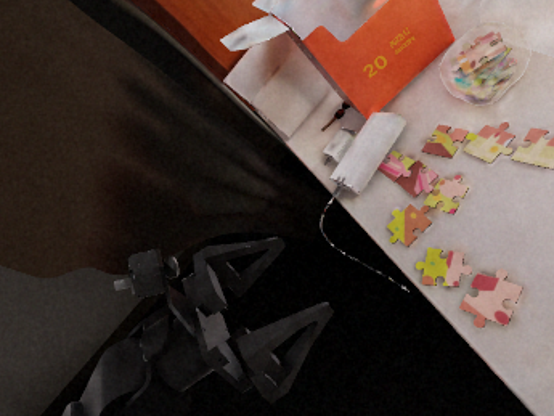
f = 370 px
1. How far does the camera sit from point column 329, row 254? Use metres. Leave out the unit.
1.62
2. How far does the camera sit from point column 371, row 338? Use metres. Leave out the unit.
1.28
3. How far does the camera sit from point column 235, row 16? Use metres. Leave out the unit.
0.93
